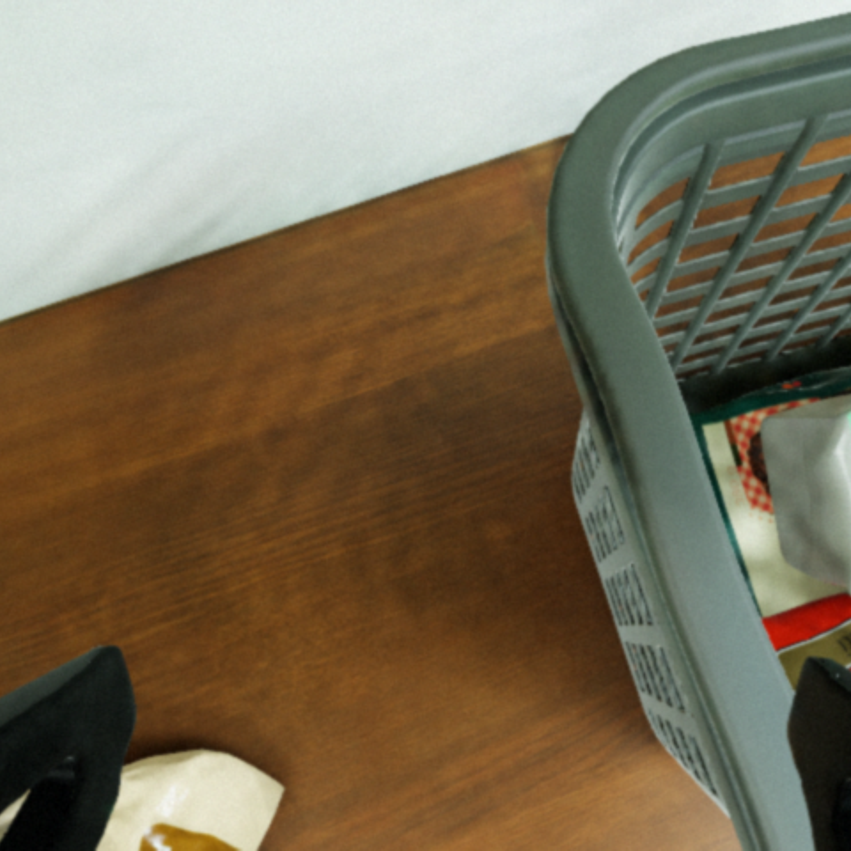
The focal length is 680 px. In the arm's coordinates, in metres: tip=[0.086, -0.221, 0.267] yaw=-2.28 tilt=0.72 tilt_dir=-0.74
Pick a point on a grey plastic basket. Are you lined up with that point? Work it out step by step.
Grey plastic basket: at (697, 637)
Spot straight below the gripper: (452, 655)
Gap right in the image: about 0.056 m
Gap up in the image: about 0.010 m
Image right, in the arm's axes = (cos(yaw), sin(yaw)) = (cos(-2.28), sin(-2.28)) = (-0.651, -0.759)
Image up, in the arm's axes = (-sin(yaw), cos(yaw)) = (0.759, -0.651)
Move = gap right * image right + gap up * image up = 0.056 * (-0.651, -0.759) + 0.010 * (0.759, -0.651) = (-0.029, -0.049) m
Goal = tip + move = (0.086, -0.221) + (-0.029, -0.049) = (0.057, -0.270) m
Length of the move = sqrt((-0.029)^2 + (-0.049)^2) = 0.057 m
Lined up (within 0.02 m)? 0.057 >= 0.02, so no
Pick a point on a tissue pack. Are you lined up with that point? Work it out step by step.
Tissue pack: at (835, 486)
Spot straight below the gripper: (452, 655)
Gap right in the image: about 0.143 m
Gap up in the image: about 0.069 m
Image right, in the arm's axes = (cos(yaw), sin(yaw)) = (cos(-2.28), sin(-2.28)) = (-0.651, -0.759)
Image up, in the arm's axes = (-sin(yaw), cos(yaw)) = (0.759, -0.651)
Move = gap right * image right + gap up * image up = 0.143 * (-0.651, -0.759) + 0.069 * (0.759, -0.651) = (-0.041, -0.153) m
Goal = tip + move = (0.086, -0.221) + (-0.041, -0.153) = (0.045, -0.374) m
Length of the move = sqrt((-0.041)^2 + (-0.153)^2) = 0.158 m
Lined up (within 0.02 m)? 0.158 >= 0.02, so no
